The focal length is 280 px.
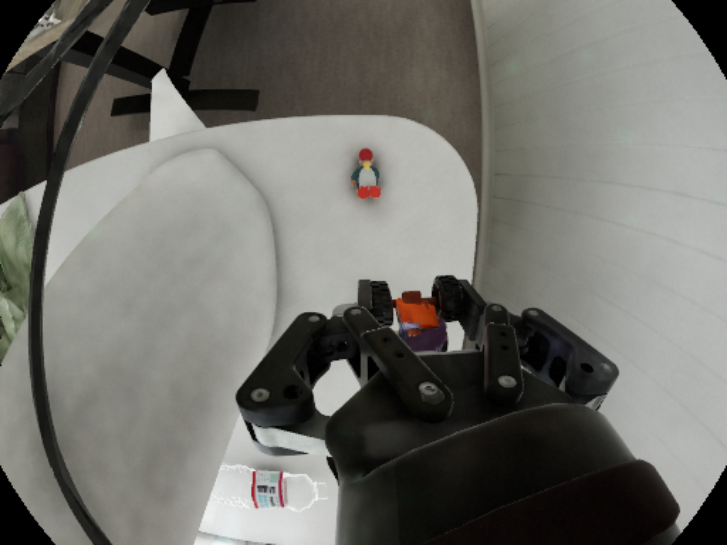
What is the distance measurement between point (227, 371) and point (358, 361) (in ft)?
0.253

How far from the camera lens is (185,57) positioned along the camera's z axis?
1.962 feet

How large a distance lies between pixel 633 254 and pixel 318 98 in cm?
97.2

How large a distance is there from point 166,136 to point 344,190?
0.525 feet

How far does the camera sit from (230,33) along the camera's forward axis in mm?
684

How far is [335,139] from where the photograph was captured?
7.60 inches

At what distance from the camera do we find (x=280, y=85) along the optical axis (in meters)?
0.781

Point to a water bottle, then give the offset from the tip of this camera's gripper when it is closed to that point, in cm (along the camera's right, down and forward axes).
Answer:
(284, 488), offset (-12.7, 25.4, 9.5)

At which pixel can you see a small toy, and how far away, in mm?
(364,173), 190 mm

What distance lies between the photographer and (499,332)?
0.323 feet

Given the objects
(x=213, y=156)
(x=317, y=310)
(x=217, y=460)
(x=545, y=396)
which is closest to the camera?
(x=545, y=396)

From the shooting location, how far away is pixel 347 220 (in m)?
0.213

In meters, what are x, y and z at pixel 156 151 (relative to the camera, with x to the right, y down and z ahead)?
(-0.174, -0.102, 0.178)

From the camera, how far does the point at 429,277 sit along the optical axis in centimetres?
23.4

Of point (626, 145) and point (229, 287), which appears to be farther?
point (626, 145)

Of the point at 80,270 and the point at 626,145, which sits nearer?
the point at 80,270

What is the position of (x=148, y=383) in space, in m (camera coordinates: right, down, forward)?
(-0.090, 0.047, 0.088)

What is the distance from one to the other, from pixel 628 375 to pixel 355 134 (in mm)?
655

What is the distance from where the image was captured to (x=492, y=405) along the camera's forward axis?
0.073 meters
